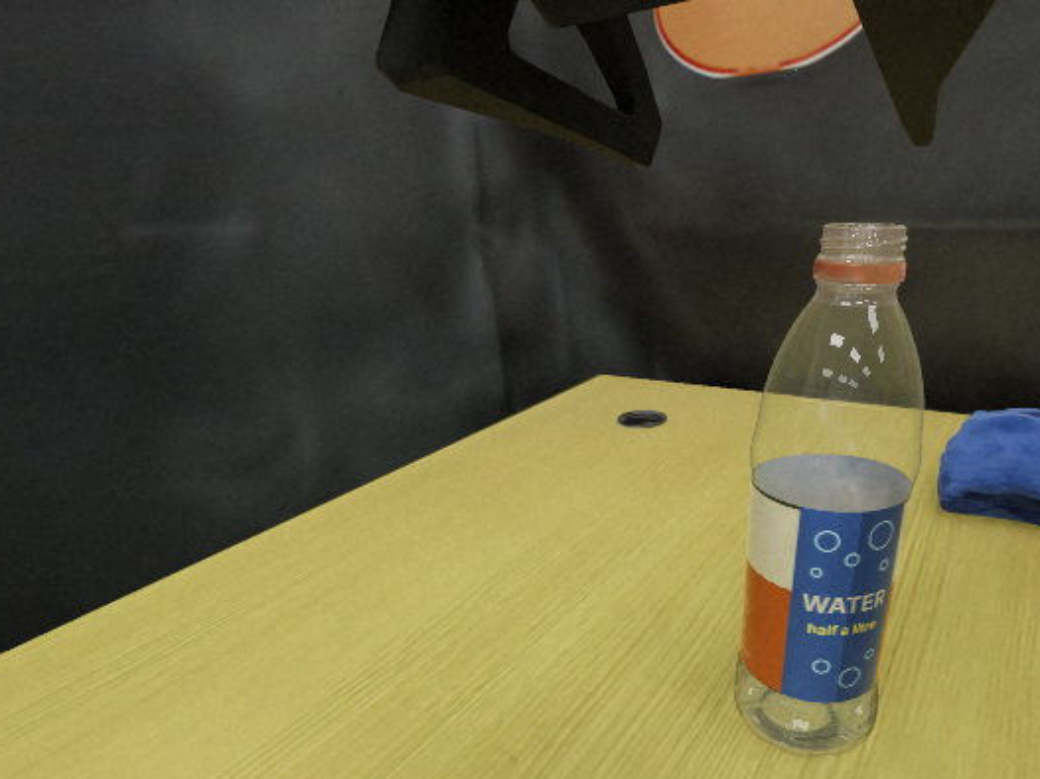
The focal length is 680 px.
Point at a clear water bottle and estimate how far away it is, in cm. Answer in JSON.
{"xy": [833, 373], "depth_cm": 23.5}
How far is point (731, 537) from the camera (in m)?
0.49
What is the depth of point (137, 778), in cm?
31.1
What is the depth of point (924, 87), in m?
0.12
